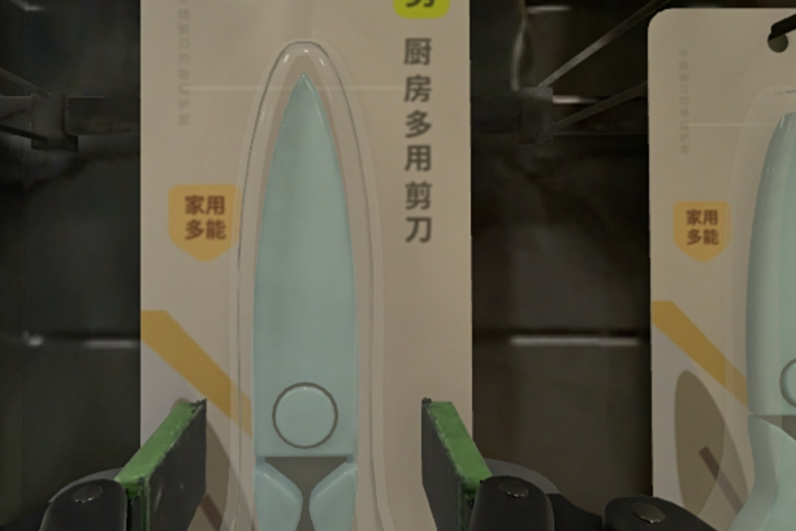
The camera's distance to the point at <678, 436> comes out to 6 in.
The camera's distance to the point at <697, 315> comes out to 6 in.
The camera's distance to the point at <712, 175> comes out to 6 in.
